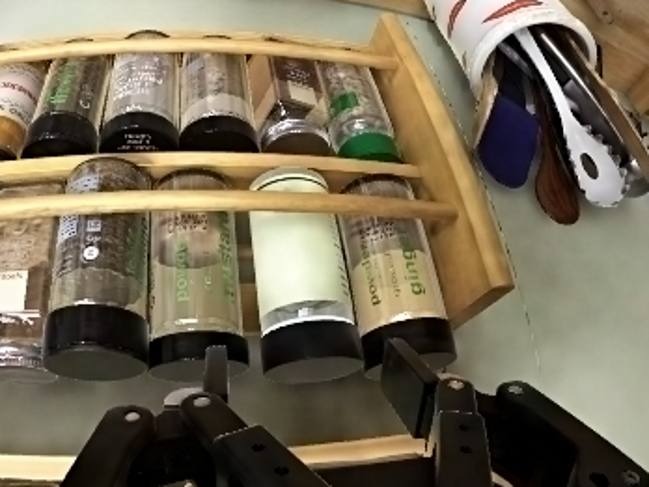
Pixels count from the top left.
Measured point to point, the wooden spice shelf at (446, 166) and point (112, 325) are 0.192 m apart.
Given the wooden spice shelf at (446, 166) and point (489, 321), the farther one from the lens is point (489, 321).
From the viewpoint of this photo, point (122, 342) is 0.165 m away.
